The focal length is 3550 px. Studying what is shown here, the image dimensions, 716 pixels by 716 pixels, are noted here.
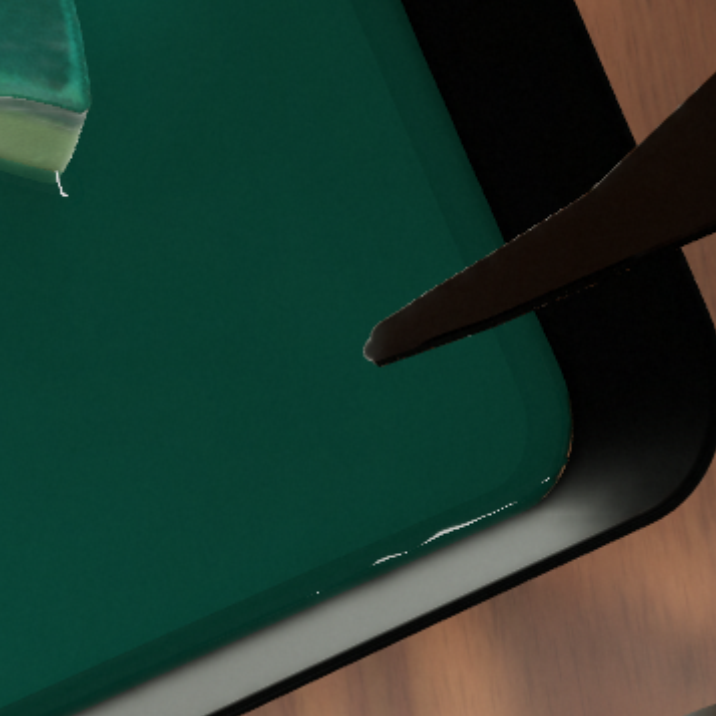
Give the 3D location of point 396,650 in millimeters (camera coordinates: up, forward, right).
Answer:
(-45, 540, 6)

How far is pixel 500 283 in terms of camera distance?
0.388 m

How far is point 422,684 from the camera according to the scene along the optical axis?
1.776ft

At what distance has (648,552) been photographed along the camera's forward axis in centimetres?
56.9

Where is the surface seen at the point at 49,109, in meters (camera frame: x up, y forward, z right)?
(0.034, 0.492, -0.043)

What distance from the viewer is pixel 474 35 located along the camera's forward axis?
1.782 feet

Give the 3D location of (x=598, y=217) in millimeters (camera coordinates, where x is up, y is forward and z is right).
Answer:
(15, 379, 26)

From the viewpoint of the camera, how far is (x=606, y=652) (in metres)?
0.560

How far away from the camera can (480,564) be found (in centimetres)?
51.3

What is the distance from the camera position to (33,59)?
19.27 inches

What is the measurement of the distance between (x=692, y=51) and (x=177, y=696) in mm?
170

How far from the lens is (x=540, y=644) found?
21.82 inches

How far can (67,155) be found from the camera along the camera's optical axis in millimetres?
508
